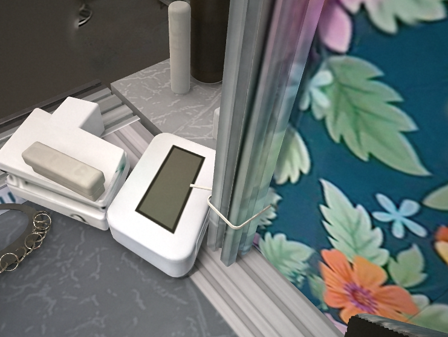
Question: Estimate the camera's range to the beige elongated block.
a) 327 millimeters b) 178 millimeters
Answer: a)

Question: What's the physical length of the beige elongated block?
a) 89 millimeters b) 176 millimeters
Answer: a)

